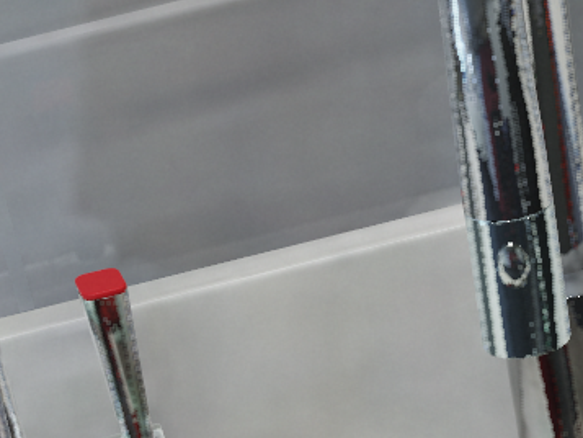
Input: the camera and the surface at (x=301, y=146) less than 2 metres apart? Write 1 for yes and 0 for no.
Output: 1
Input: how far away is the surface at (x=343, y=48) from the camera in this shot
Give it in meters. Reply in plain English.
Output: It's 1.2 metres away.
Input: how far away is the surface at (x=190, y=285) from the camera in this shot
Give it in meters. Reply in plain English.
Output: Maybe 1.2 metres.
Input: If I'm looking through this camera, how far away is the surface at (x=412, y=159)? Give it in meters. Reply in plain English.
Output: That's 1.2 metres.
Input: Looking at this photo, what's the depth of the surface at (x=240, y=237)? Give it in meters. Reply in plain English.
Output: It's roughly 1.2 metres from the lens.
Input: distance from camera to the surface at (x=405, y=316)? Give it in meters. Reply in plain English.
Output: Somewhere near 1.3 metres.
Input: At what distance from the camera does the surface at (x=271, y=134) appear? Give it in meters. Reply in plain English.
Output: Around 1.2 metres.
